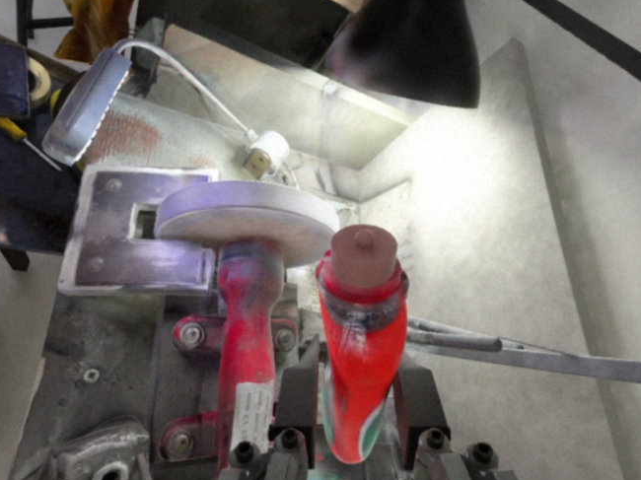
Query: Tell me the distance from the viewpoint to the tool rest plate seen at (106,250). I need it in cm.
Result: Somewhere near 27.4 cm.
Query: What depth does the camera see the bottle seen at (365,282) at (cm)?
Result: Roughly 11.7 cm.
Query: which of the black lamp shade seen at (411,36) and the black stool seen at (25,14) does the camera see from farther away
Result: The black stool, I'd say.
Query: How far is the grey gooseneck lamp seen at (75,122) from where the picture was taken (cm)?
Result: 19.7 cm, roughly.
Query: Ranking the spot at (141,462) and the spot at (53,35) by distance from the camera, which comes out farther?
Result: I think the spot at (53,35).
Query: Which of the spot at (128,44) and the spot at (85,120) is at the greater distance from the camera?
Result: The more distant is the spot at (128,44).
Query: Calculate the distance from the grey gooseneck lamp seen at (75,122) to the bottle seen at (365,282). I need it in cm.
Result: 17.7 cm or so.
